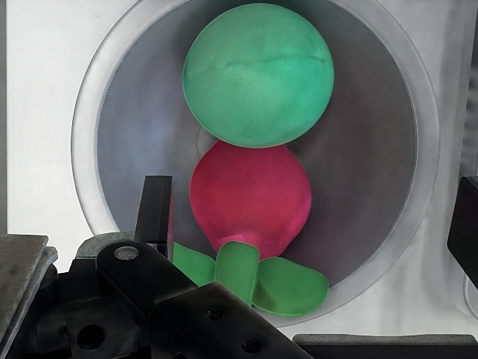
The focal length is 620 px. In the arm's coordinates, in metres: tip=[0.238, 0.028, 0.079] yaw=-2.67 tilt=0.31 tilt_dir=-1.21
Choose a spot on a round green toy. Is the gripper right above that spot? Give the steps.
Round green toy: at (282, 59)
Where the gripper would land: (250, 161)
Offset right in the picture ≈ 0.008 m
Offset up in the picture ≈ 0.045 m
Picture right, in the arm's axes = (cos(yaw), sin(yaw)) = (cos(-2.67), sin(-2.67)) = (-0.891, -0.454)
Picture up, in the arm's axes = (-sin(yaw), cos(yaw)) = (0.454, -0.891)
Move = offset right * picture right + offset up * picture up = 0.008 * (-0.891, -0.454) + 0.045 * (0.454, -0.891) = (0.013, -0.044) m
Target = tip + move = (0.238, 0.028) + (0.013, -0.044) = (0.251, -0.016) m
Distance to move = sqrt(0.013^2 + (-0.044)^2) = 0.046 m
Lined up (within 0.02 m)? 0.046 >= 0.02, so no
